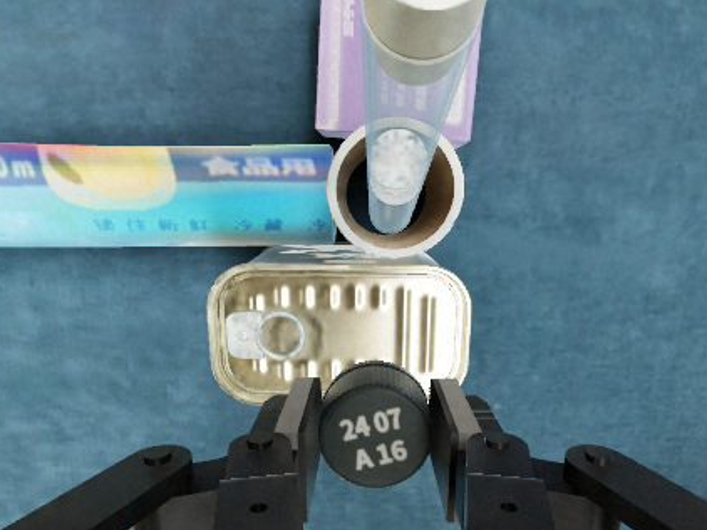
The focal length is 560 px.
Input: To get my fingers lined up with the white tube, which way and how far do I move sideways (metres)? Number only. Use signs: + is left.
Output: -0.027
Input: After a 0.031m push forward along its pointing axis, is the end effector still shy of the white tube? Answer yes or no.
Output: yes
